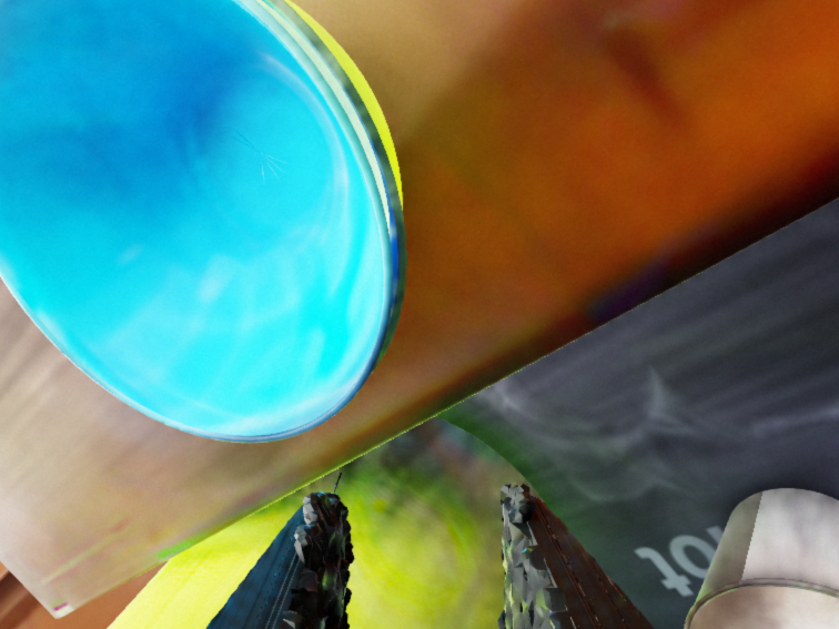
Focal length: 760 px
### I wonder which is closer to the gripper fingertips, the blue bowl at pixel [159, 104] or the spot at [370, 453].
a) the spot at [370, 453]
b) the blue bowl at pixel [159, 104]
b

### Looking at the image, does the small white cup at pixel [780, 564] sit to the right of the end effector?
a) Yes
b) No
a

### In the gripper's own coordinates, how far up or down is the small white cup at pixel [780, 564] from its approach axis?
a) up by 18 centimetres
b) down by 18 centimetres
b

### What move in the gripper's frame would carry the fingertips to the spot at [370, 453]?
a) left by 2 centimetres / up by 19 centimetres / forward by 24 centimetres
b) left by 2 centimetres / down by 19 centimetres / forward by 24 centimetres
b

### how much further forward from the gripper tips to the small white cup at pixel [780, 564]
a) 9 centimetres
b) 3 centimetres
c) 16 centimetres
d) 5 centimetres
c

